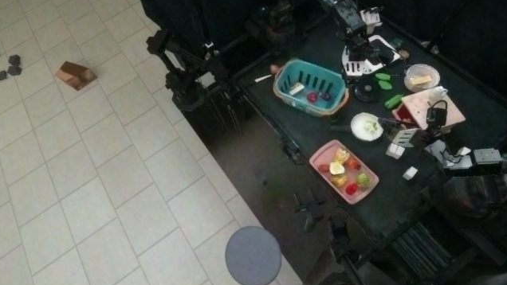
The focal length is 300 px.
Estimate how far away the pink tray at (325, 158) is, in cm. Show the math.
Actual size ≈ 15.0 cm
Edges: (330, 184), (357, 157)
Apparent size = √((357 - 330)² + (184 - 157)²) = 38 px
Depth = focal length × actual size / apparent size = 300 × 15.0 / 38 = 118.4 cm
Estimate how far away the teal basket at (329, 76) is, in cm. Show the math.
Actual size ≈ 28.9 cm
Edges: (275, 74), (345, 102)
Apparent size = √((345 - 275)² + (102 - 74)²) = 75 px
Depth = focal length × actual size / apparent size = 300 × 28.9 / 75 = 115.6 cm
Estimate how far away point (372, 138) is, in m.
1.15
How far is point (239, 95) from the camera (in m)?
1.17
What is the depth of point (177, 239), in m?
1.82
